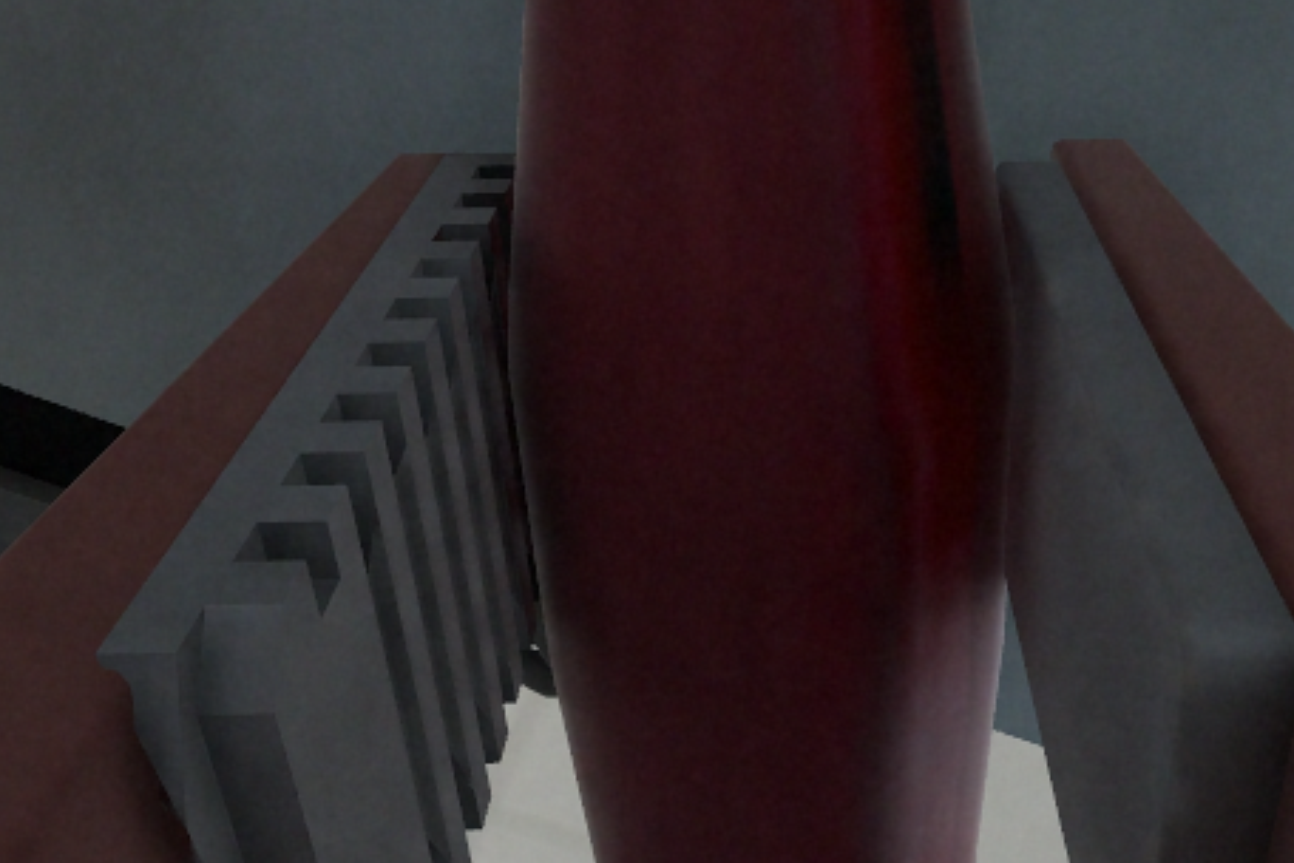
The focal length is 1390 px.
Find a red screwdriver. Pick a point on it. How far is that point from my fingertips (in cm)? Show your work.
Where the fingertips would meet: pixel (768, 327), depth ≈ 7.4 cm
Red screwdriver: pixel (801, 591), depth ≈ 6.0 cm
Ahead = object depth - fingertip depth = 6.0 - 7.4 = -1.4 cm
Right of the fingertips ≈ 0.2 cm
Down from the fingertips ≈ 1.3 cm
Distance = √(ahead² + right² + down²) = √((-1.4)² + 0.2² + 1.3²) = 1.9 cm
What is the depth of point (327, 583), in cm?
4.0
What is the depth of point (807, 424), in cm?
5.6
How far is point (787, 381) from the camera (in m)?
0.056
